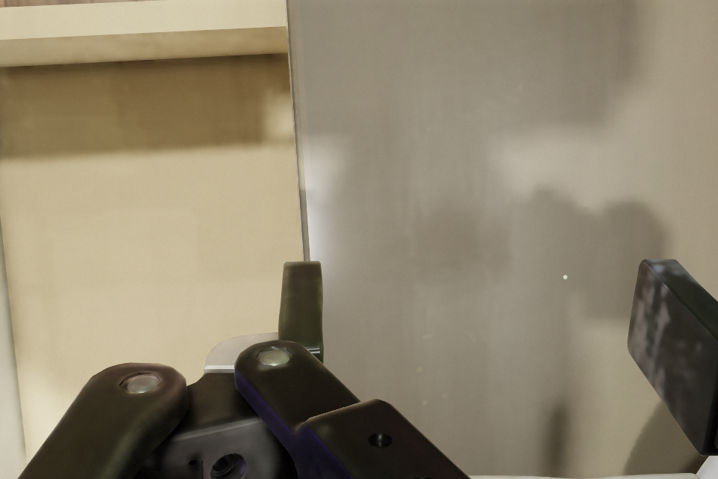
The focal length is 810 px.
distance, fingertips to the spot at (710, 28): 14.2 cm
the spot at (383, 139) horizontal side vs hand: left
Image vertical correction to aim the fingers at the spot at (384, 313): down
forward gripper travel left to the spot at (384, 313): 7.3 cm
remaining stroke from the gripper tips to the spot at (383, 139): 8.7 cm
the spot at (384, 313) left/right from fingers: left 1.3 cm
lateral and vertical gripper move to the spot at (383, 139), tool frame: left 1.3 cm and up 1.1 cm
